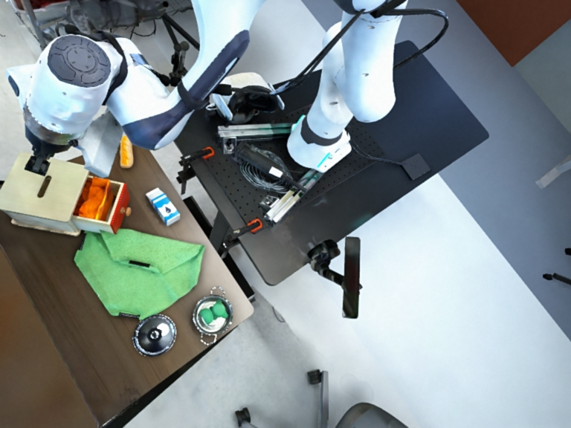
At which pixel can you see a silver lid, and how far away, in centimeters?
(153, 334), 81.9 centimeters

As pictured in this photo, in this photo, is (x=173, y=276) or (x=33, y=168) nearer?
(x=33, y=168)

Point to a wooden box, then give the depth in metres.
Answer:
(41, 196), 0.860 metres

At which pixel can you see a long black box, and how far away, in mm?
[252, 157], 1001 mm

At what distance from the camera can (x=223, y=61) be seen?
484 mm

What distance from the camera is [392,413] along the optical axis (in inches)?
65.28

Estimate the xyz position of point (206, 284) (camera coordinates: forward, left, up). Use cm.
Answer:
(91.3, 21.4, -19.0)

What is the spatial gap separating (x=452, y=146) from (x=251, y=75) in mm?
876

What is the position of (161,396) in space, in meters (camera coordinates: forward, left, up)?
(1.385, 0.507, -0.747)

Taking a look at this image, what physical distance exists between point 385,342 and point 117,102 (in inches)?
67.67

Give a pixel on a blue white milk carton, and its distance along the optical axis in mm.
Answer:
(159, 206), 912 mm

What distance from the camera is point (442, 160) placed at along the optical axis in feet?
4.367

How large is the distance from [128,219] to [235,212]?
28.9 cm

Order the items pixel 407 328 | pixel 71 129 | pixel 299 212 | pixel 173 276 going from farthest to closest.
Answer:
pixel 407 328
pixel 299 212
pixel 173 276
pixel 71 129

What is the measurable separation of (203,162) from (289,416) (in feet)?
3.925

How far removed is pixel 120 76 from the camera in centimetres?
49.2

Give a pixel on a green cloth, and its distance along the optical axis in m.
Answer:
[117,275], 0.854 m

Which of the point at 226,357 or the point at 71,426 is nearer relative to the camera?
the point at 71,426

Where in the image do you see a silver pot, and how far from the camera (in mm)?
[222, 322], 888 mm

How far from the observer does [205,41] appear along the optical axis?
47.0 centimetres

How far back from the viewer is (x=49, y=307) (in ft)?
2.581

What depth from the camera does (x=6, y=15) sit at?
180.1cm

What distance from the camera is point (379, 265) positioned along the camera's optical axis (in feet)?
6.413
